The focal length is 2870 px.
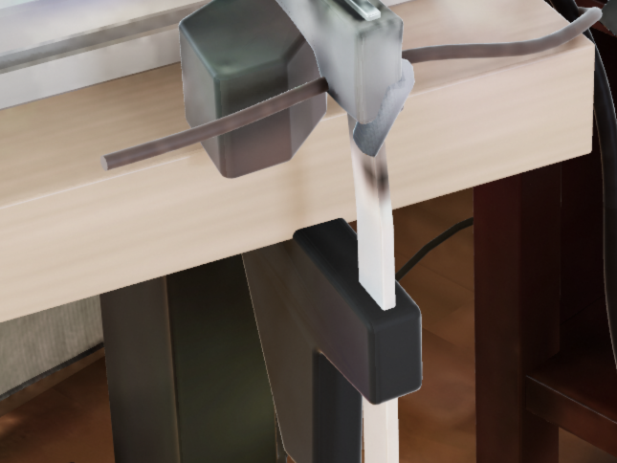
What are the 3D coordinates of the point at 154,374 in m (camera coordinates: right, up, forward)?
(-0.073, -0.068, 1.358)

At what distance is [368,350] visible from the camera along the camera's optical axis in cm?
94.5

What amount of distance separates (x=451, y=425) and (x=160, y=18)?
1.03 meters

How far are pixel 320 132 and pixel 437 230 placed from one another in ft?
4.03

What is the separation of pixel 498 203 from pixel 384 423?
771mm

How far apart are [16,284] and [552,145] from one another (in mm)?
199

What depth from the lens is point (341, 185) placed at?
97.2 cm

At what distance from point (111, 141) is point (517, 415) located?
89.8 centimetres

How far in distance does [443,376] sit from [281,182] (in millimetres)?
1079

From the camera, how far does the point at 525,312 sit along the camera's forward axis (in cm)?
176.8

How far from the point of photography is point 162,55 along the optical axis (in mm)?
978

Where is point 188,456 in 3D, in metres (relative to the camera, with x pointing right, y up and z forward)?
(-0.056, -0.106, 1.355)

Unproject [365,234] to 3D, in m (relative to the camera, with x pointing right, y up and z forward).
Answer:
(0.019, -0.001, 0.938)

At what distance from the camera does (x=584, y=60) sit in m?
0.99

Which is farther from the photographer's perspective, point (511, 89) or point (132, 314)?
point (132, 314)

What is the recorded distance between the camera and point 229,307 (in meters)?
1.32

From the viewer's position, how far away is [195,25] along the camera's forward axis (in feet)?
3.06

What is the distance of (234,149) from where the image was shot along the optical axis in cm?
92.0

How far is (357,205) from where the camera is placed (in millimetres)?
937
